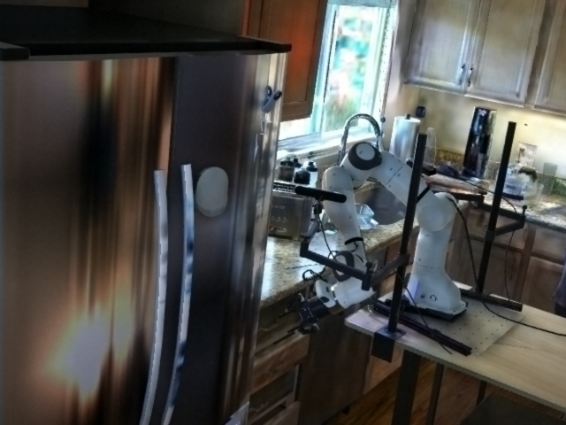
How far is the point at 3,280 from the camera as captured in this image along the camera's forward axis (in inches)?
57.81

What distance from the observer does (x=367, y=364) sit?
3555 millimetres

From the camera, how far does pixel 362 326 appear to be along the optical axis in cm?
263.7

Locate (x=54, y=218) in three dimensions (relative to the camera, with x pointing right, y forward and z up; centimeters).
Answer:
(-44.0, 151.4, -1.1)

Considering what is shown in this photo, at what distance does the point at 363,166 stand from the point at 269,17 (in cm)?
61.6

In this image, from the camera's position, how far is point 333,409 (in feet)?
11.165

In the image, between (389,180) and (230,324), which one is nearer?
(230,324)

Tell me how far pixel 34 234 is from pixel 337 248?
175.9cm

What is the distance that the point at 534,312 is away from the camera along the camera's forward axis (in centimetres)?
291.8

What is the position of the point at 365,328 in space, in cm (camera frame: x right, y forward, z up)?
(27.9, 262.7, -39.0)

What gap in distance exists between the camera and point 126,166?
1645 millimetres

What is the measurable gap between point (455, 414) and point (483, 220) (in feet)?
3.359

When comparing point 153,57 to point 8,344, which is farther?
point 153,57

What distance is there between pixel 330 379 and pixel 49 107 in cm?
215.0

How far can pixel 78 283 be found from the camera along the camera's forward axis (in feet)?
5.270

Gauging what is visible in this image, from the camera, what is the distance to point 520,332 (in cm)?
272.7

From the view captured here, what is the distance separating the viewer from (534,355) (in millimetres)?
2564

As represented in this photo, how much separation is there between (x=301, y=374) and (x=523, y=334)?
0.852 m

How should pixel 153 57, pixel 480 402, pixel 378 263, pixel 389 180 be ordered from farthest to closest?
pixel 378 263 → pixel 480 402 → pixel 389 180 → pixel 153 57

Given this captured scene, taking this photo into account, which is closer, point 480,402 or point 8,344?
point 8,344

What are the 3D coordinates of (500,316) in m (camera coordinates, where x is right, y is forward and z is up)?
(0.771, 2.753, -0.369)

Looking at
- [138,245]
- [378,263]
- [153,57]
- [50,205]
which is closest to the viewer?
[50,205]

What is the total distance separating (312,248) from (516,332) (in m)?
0.836
